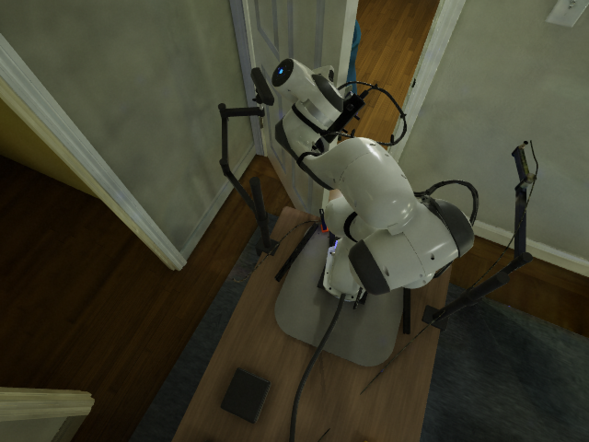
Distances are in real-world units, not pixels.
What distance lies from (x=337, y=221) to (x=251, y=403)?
597 mm

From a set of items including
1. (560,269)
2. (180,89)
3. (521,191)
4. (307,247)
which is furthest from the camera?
(560,269)

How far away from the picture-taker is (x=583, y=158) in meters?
1.42

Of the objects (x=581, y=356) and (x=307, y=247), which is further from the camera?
(x=581, y=356)

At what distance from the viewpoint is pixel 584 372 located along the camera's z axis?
1.74 m

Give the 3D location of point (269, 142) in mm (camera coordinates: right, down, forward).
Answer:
(-166, -515, 2185)

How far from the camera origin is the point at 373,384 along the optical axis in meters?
1.05

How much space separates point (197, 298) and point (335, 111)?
1541 mm

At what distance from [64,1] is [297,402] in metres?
1.30

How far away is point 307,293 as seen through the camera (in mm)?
1181

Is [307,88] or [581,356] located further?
[581,356]

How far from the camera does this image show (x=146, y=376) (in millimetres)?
1759

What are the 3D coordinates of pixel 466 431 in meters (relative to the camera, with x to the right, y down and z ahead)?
(0.835, 1.023, 1.623)

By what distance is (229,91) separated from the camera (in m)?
1.80

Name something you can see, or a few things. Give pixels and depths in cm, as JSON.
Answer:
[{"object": "small computer", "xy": [247, 389], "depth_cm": 99.7}]

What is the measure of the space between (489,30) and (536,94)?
0.32m

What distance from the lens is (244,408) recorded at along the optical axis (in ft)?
3.20

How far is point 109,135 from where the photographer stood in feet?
3.87
